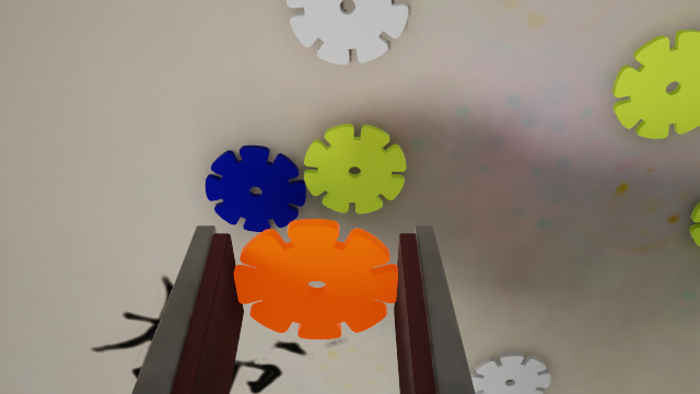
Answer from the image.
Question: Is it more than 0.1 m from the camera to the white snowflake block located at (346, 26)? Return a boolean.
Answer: True

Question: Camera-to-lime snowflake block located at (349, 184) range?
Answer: 0.190 m.

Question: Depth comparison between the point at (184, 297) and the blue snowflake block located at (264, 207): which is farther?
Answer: The blue snowflake block located at (264, 207).

